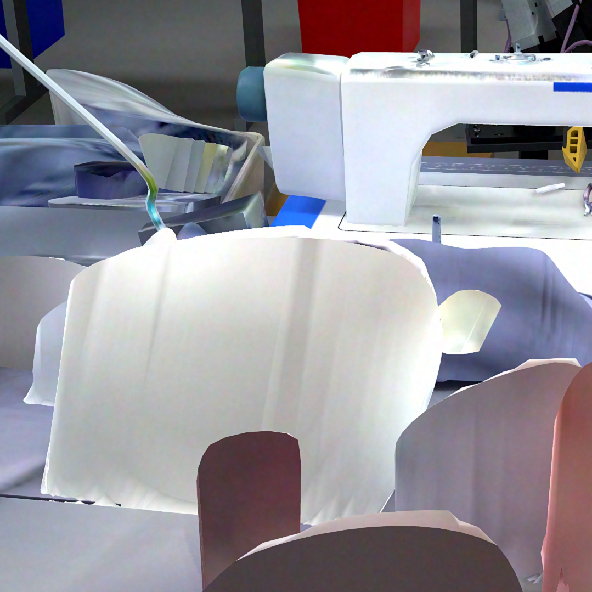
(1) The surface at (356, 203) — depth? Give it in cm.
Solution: 204 cm
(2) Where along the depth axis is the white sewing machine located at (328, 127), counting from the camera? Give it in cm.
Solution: 200 cm
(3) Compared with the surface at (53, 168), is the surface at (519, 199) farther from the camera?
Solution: no
